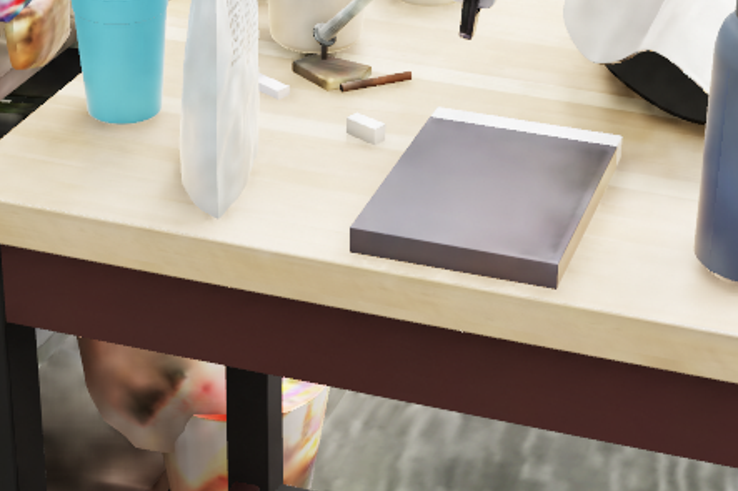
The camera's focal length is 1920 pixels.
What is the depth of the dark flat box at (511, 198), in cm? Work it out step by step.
Real size ≈ 15.4 cm
Endpoints: (386, 176), (594, 213)
Size in pixels = √((594 − 386)² + (213 − 176)²) = 211 px
Depth = focal length × real size / size in pixels = 1920 × 15.4 / 211 = 140.1 cm
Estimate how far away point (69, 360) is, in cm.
297.3
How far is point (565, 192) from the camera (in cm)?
139.0
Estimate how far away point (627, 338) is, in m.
1.29
